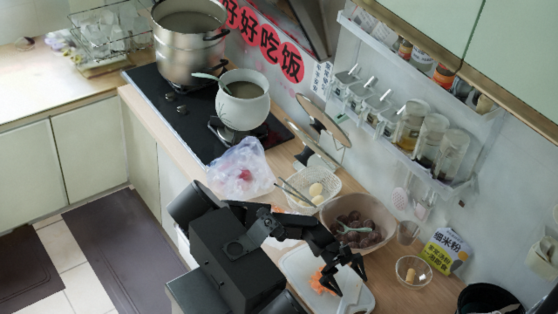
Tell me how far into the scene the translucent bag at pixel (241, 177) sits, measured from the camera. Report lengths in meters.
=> 2.17 metres.
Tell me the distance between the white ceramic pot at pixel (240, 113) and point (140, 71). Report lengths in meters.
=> 0.66 metres.
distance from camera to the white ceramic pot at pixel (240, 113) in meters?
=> 2.30 metres.
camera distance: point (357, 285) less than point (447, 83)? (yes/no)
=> No.
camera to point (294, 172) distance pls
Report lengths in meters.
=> 2.35 metres.
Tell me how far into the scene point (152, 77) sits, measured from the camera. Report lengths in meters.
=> 2.68 metres.
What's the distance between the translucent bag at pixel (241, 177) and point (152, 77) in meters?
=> 0.80 metres.
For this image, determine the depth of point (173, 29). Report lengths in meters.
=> 2.52 metres.
